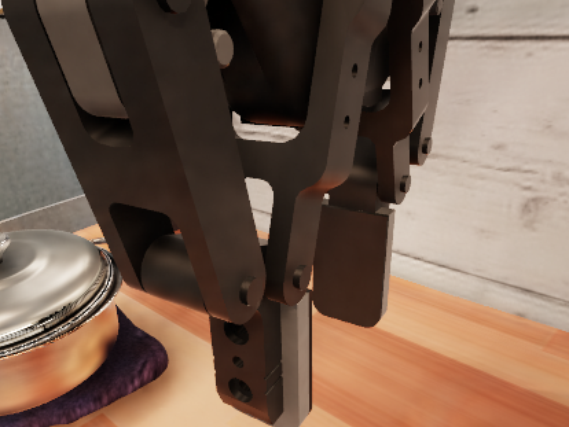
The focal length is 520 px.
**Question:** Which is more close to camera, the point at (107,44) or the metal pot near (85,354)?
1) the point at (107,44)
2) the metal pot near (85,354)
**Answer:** 1

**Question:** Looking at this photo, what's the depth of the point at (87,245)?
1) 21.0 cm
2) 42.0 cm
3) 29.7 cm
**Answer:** 1

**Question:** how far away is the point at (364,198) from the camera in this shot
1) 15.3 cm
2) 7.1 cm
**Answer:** 1

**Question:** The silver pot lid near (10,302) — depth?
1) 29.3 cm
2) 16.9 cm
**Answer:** 2

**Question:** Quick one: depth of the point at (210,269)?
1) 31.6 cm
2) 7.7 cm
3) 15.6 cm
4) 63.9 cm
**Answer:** 2

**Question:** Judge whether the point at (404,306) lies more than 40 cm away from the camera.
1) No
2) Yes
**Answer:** 1

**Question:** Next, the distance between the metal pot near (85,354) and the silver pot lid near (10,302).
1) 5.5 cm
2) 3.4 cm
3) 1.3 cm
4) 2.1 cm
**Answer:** 2

